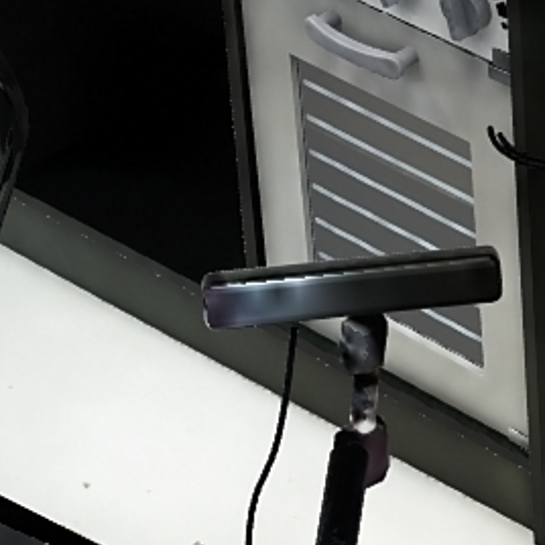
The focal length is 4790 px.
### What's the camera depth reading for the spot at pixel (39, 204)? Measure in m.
Roughly 3.91 m from the viewpoint.

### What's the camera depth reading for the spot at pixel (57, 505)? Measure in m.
Roughly 3.71 m from the viewpoint.

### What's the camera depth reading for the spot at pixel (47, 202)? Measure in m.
Roughly 3.91 m from the viewpoint.

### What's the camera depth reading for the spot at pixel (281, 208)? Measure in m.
Roughly 3.69 m from the viewpoint.

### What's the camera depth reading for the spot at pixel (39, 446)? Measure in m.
Roughly 3.77 m from the viewpoint.

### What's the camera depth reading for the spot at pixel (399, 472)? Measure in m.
Roughly 3.71 m from the viewpoint.

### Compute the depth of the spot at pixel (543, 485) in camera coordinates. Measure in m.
Approximately 3.58 m.

